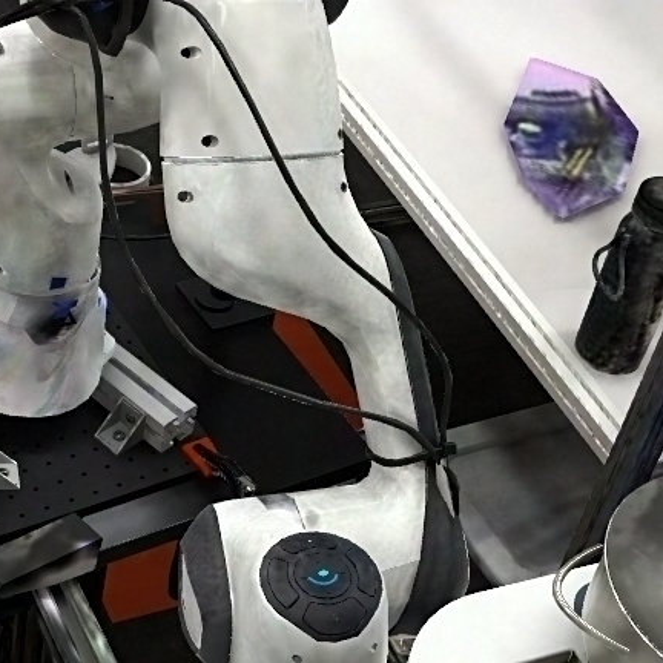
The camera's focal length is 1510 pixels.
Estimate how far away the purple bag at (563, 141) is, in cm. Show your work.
True size ≈ 18.3 cm
Edges: (504, 122), (630, 164)
Size in pixels = √((630 − 504)² + (164 − 122)²) = 133 px
Distance = focal length × true size ÷ size in pixels = 1510 × 18.3 ÷ 133 = 207.8 cm
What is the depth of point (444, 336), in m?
2.94
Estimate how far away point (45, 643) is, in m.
0.67
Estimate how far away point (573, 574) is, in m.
0.67
